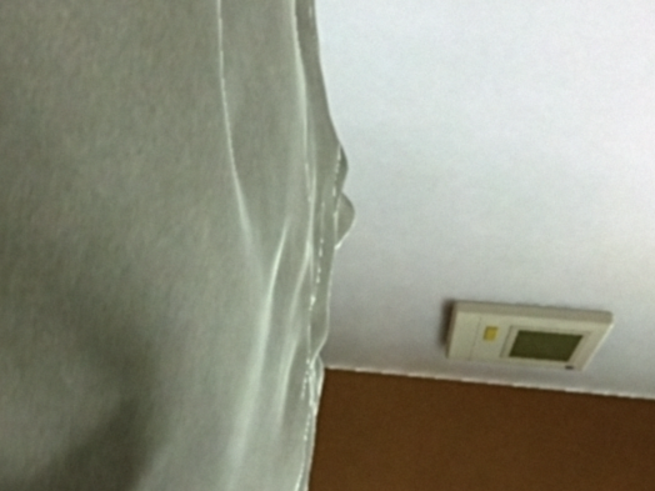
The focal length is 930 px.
which of pixel (399, 302) and pixel (425, 375) does the camera see from farther away
[A] pixel (425, 375)
[B] pixel (399, 302)
[A] pixel (425, 375)
dist pixel (425, 375) to pixel (183, 395)?
[A] 89.1 cm
[B] 41.5 cm
[A] 89.1 cm
Depth comparison between pixel (183, 395) and pixel (405, 474): which is farther?
[A] pixel (405, 474)
[B] pixel (183, 395)
[A] pixel (405, 474)
Please give distance of pixel (510, 426) from pixel (116, 1).
[A] 93.4 cm
[B] 133.0 cm
[A] 93.4 cm
Can you estimate how far pixel (399, 302) is from pixel (405, 474)?
[A] 24.5 cm
[B] 49.2 cm
[C] 98.6 cm
[A] 24.5 cm
How far back from the lens is pixel (510, 426)?
[A] 99.9 cm
[B] 59.5 cm
[C] 35.4 cm
[D] 167.7 cm
[A] 99.9 cm
I'd like to know which is nearer the camera: pixel (239, 271) or pixel (116, 1).
[A] pixel (239, 271)
[B] pixel (116, 1)
[B] pixel (116, 1)
